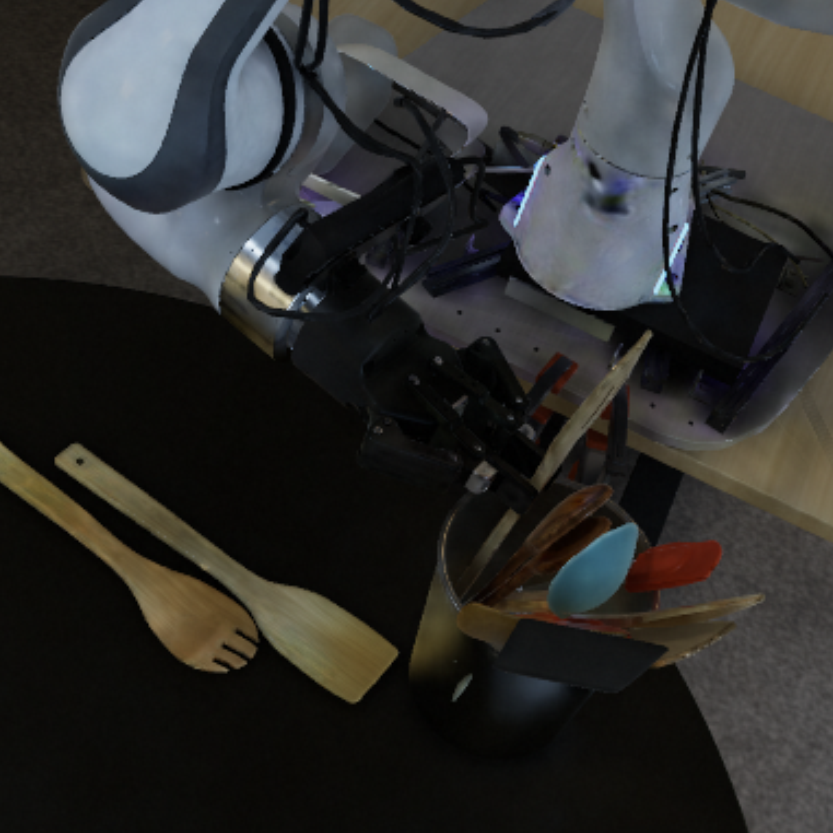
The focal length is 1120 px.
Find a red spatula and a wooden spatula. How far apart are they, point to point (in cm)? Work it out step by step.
Red spatula: at (689, 560), depth ≈ 66.4 cm
Wooden spatula: at (307, 637), depth ≈ 80.8 cm
Difference in the image plane ≈ 25.0 cm
Depth difference = 80.8 - 66.4 = 14.4 cm
Distance = √(difference in the image plane² + depth difference²) = √(25.0² + 14.4²) = 28.9 cm
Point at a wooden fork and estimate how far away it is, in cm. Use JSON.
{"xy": [191, 613], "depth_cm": 80.5}
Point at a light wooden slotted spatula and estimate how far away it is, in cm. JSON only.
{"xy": [606, 392], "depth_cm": 59.0}
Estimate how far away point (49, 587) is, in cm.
79.9
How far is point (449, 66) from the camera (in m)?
1.261
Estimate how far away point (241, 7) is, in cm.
52.4
